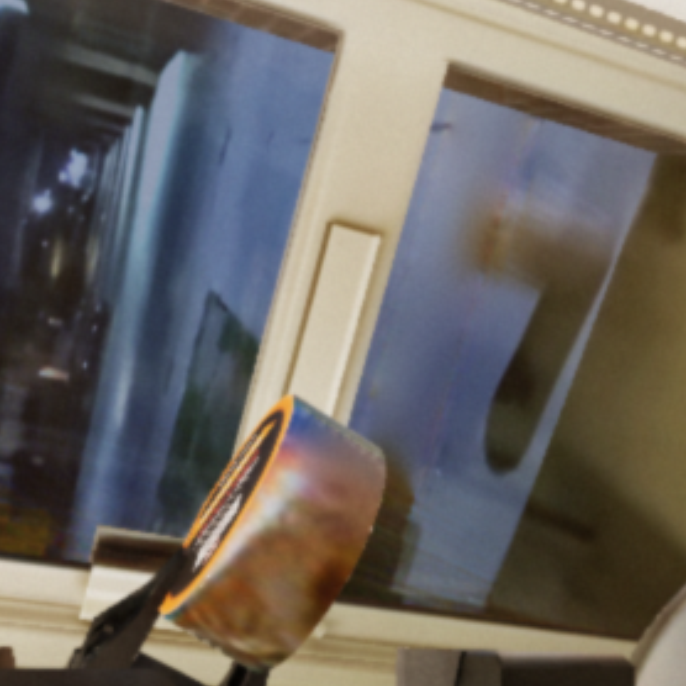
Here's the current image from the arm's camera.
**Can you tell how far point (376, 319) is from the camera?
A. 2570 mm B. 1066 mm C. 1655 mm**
B. 1066 mm

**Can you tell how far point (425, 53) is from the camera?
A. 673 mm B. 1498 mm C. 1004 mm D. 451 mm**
C. 1004 mm

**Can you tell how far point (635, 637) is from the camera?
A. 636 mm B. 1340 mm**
B. 1340 mm

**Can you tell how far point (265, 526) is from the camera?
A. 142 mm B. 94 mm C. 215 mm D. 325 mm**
D. 325 mm

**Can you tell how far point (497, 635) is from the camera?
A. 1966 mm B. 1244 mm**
B. 1244 mm

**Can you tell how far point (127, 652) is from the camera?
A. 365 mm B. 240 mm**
A. 365 mm

